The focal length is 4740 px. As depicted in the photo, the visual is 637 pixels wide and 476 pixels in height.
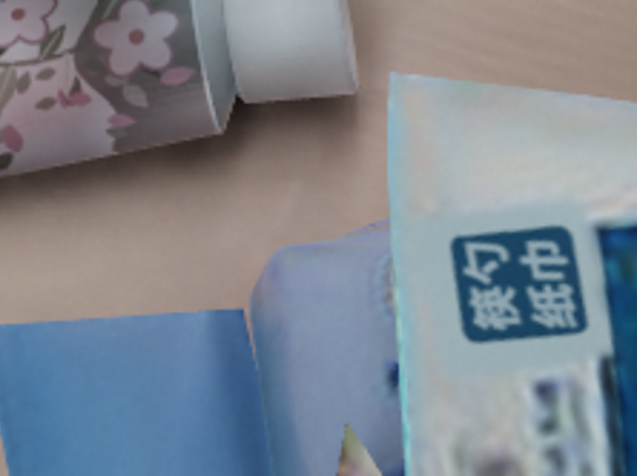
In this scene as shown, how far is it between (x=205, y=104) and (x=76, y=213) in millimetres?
38

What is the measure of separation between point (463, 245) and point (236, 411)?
98 mm

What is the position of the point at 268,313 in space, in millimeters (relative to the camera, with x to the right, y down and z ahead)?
(-9, 13, 803)

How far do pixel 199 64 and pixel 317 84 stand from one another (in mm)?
23

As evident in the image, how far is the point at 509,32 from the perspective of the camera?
88.7cm

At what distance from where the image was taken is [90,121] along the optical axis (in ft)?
2.81

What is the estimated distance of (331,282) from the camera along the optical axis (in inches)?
30.80

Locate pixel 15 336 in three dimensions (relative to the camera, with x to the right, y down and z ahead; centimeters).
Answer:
(-5.2, 1.7, 81.0)

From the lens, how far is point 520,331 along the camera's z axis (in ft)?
2.41

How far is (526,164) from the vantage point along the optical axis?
2.421ft

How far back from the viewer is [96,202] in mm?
878

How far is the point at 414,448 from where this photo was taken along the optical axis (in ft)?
2.42

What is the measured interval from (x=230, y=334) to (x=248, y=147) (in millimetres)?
61

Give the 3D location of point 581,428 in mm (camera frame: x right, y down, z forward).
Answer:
(40, 29, 729)

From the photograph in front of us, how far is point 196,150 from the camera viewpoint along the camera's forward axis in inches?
34.67

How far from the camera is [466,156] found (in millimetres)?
741
